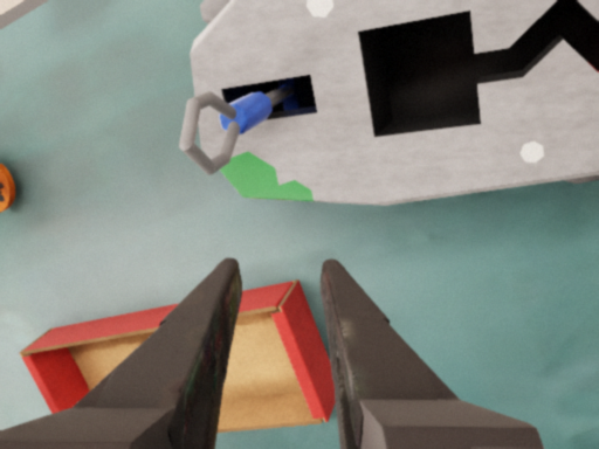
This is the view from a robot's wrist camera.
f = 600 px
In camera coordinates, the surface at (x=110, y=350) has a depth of 42 cm.
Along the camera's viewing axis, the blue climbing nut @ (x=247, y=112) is 19 cm out.
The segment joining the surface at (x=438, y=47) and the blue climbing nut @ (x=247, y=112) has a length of 9 cm.
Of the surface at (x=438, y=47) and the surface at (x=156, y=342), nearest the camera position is the surface at (x=156, y=342).
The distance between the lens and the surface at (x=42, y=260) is 41 cm.
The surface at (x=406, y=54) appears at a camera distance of 24 cm.
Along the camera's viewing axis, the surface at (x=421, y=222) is 32 cm out.
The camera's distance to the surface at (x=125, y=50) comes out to 33 cm.
